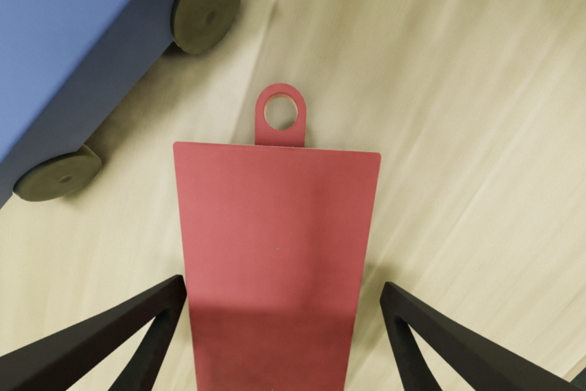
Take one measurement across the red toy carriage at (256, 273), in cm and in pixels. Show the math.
Physical size ≈ 7.2 cm
Opposite edges: (186, 281), (364, 263)
Size in pixels = sqrt((364 - 186)^2 + (281 - 263)^2) = 179 px
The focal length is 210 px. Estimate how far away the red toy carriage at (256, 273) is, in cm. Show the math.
Distance from the camera = focal length * physical size / size in pixels = 210 * 7.2 / 179 = 8.4 cm
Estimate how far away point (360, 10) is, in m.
0.099
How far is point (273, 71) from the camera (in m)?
0.106
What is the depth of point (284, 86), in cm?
7.7
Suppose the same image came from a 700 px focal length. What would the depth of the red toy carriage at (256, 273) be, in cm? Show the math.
Distance from the camera = focal length * physical size / size in pixels = 700 * 7.2 / 179 = 28.2 cm
